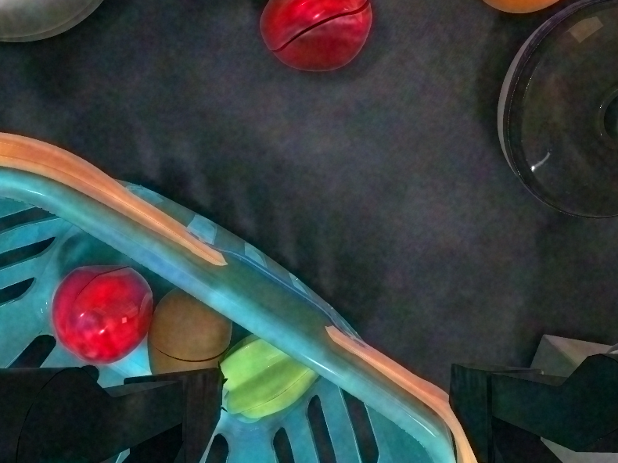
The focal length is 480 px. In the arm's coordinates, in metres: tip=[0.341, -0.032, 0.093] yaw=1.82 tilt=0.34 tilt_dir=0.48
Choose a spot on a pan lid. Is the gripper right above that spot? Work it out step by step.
Pan lid: at (567, 123)
Spot straight below the gripper: (313, 214)
Gap right in the picture ~ 0.129 m
Gap up in the picture ~ 0.060 m
Picture right, in the arm's axes = (cos(yaw), sin(yaw)) = (cos(1.82), sin(1.82)) = (-0.247, 0.969)
Picture up, in the arm's axes = (-sin(yaw), cos(yaw)) = (-0.969, -0.247)
Move = gap right * picture right + gap up * picture up = 0.129 * (-0.247, 0.969) + 0.060 * (-0.969, -0.247) = (-0.090, 0.110) m
Target = tip + move = (0.341, -0.032) + (-0.090, 0.110) = (0.251, 0.078) m
Length of the move = sqrt((-0.090)**2 + 0.110**2) = 0.142 m
Lined up (within 0.02 m)? 0.142 >= 0.02, so no
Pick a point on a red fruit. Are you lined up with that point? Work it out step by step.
Red fruit: at (120, 310)
Spot straight below the gripper: (313, 214)
Gap right in the picture ~ -0.104 m
Gap up in the picture ~ -0.035 m
Picture right, in the arm's axes = (cos(yaw), sin(yaw)) = (cos(1.82), sin(1.82)) = (-0.247, 0.969)
Picture up, in the arm's axes = (-sin(yaw), cos(yaw)) = (-0.969, -0.247)
Move = gap right * picture right + gap up * picture up = -0.104 * (-0.247, 0.969) + (-0.035) * (-0.969, -0.247) = (0.060, -0.092) m
Target = tip + move = (0.341, -0.032) + (0.060, -0.092) = (0.401, -0.124) m
Length of the move = sqrt(0.060**2 + (-0.092)**2) = 0.110 m
Lined up (within 0.02 m)? 0.110 >= 0.02, so no
